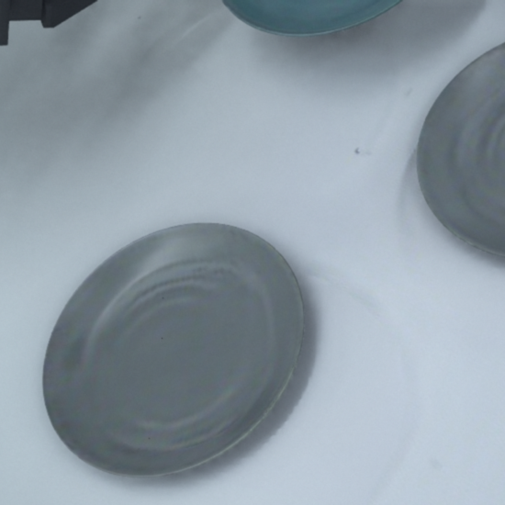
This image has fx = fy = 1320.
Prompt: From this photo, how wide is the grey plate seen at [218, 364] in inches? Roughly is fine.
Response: 7 inches

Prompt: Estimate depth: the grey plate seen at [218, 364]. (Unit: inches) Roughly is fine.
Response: 33 inches

